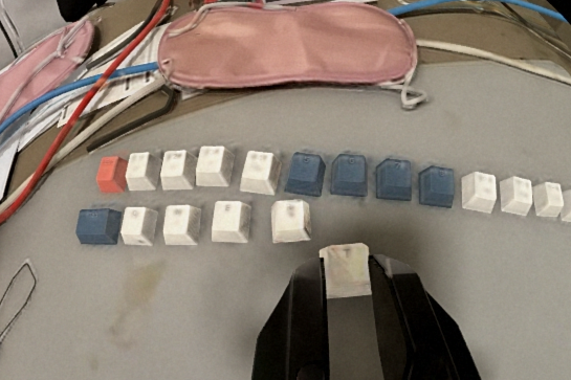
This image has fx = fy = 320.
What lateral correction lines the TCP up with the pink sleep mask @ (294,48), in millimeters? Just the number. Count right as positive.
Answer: -24
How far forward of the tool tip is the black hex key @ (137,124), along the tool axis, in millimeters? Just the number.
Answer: 82
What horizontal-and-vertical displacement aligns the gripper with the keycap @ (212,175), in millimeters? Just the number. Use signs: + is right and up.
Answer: -62, +17
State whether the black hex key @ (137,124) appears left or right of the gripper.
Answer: left
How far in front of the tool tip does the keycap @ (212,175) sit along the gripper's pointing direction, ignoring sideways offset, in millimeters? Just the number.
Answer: 51
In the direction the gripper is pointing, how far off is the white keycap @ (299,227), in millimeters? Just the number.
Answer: 32
